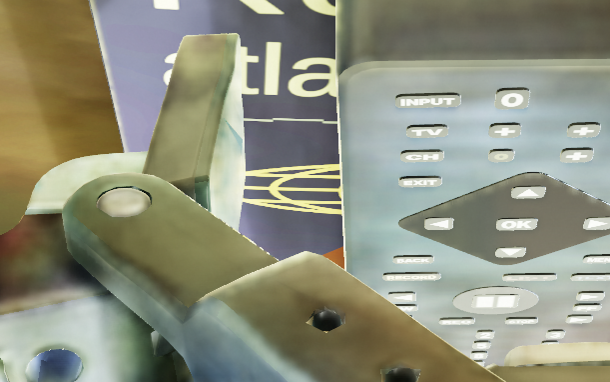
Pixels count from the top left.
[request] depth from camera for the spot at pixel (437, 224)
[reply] approximately 18.7 centimeters
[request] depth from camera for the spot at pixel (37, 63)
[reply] approximately 25.6 centimeters
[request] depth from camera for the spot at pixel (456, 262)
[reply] approximately 20.3 centimeters
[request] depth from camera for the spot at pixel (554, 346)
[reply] approximately 10.0 centimeters
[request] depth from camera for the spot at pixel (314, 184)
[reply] approximately 23.7 centimeters
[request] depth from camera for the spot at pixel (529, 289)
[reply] approximately 21.5 centimeters
